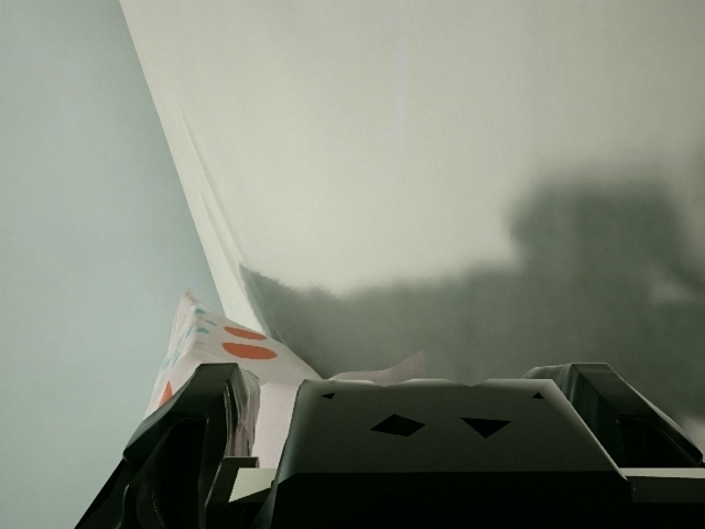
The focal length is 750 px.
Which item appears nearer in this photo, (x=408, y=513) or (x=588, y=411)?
(x=408, y=513)

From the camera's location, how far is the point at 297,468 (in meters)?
0.075

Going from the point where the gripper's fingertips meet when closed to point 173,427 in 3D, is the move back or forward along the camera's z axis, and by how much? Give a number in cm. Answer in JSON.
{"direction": "back", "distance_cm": 5.7}

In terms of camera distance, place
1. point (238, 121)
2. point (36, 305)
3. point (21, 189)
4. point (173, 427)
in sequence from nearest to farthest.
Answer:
1. point (173, 427)
2. point (238, 121)
3. point (21, 189)
4. point (36, 305)

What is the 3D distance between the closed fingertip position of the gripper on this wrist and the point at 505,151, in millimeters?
70

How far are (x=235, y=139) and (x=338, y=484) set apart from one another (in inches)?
19.77

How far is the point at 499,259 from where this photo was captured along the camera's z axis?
228 millimetres

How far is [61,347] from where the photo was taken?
1.128 meters

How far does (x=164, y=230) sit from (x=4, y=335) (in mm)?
271

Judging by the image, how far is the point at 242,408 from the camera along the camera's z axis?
0.144 metres

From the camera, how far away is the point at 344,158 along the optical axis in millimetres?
331

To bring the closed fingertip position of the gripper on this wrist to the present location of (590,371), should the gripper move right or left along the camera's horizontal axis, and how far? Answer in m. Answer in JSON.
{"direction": "right", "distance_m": 0.037}

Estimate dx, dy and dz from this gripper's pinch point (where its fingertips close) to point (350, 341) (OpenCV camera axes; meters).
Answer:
(-0.010, 0.017, 0.271)

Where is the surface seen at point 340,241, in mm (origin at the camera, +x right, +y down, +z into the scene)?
(-6, -12, 389)

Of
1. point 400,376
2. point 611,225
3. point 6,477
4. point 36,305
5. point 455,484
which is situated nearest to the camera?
point 455,484

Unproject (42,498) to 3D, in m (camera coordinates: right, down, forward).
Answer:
(-0.525, 0.396, 1.268)

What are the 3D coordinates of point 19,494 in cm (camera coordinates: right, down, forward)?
(-55.2, 38.1, 124.1)

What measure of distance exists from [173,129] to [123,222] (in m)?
0.228

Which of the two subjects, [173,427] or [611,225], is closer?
[173,427]

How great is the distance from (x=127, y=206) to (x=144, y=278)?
4.97 inches

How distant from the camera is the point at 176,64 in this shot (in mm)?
675

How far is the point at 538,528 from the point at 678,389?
4.32 inches

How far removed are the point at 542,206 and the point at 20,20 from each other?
0.849 m

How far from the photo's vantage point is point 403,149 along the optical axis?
0.265 metres

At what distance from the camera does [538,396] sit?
95 millimetres

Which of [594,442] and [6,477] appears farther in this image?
[6,477]

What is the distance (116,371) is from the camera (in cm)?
119.6
